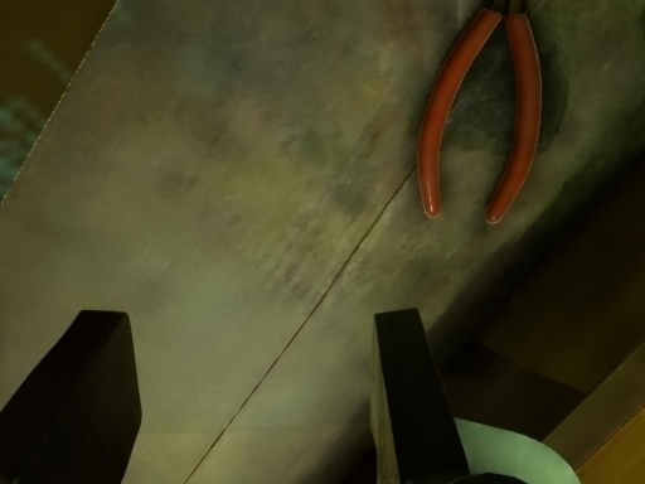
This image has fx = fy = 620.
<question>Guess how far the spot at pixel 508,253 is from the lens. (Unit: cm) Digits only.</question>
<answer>29.3</answer>
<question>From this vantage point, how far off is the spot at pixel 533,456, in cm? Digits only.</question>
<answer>6.7</answer>
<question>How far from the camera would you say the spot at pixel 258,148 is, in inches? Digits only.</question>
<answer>10.7</answer>
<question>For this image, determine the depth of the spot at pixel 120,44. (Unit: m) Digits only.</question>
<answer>0.255</answer>
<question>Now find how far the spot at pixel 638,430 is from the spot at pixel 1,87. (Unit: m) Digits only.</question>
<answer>1.295</answer>
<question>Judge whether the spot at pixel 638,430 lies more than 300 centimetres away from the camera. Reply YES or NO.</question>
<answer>NO</answer>
